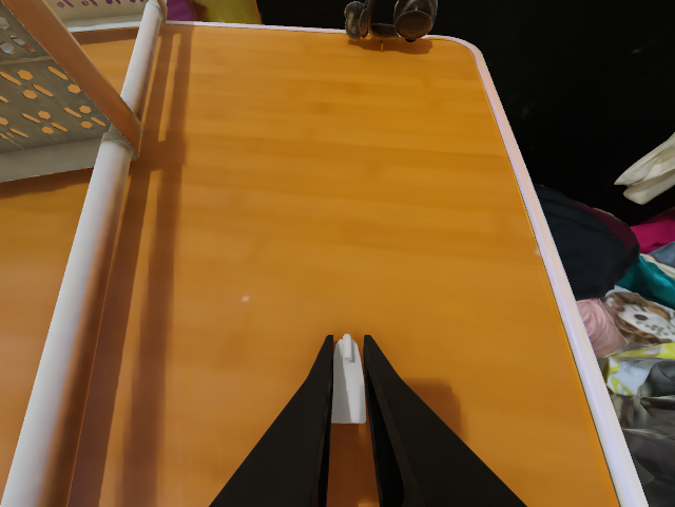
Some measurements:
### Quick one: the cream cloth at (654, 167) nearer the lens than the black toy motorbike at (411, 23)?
Nope.

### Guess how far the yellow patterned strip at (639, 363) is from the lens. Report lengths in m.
Approx. 0.705 m.

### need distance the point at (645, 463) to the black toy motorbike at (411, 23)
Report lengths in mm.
Approx. 1079 mm.

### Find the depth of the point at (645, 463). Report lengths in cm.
Approx. 55.7 cm.

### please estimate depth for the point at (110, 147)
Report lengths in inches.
Approx. 6.3 in.

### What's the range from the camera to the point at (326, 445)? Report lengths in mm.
Approx. 85 mm.

